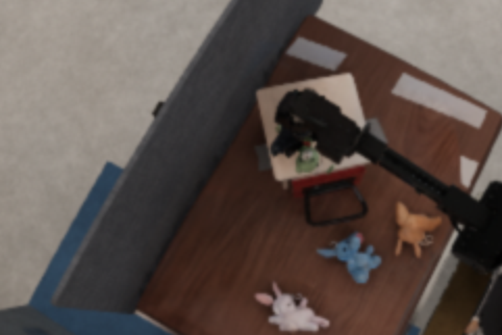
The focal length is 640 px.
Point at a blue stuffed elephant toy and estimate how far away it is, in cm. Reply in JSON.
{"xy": [361, 261], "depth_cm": 100.2}
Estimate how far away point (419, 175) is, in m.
0.736
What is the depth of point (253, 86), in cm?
106.5
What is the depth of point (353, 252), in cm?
100.2
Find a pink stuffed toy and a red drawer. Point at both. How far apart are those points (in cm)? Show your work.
Pink stuffed toy: at (303, 317), depth ≈ 98.2 cm
Red drawer: at (307, 190), depth ≈ 100.1 cm
Offset across the image ≈ 19.7 cm
Depth offset = 100.1 - 98.2 = 1.9 cm
Distance = sqrt(offset across the image^2 + depth offset^2) = sqrt(19.7^2 + 1.9^2) = 19.8 cm
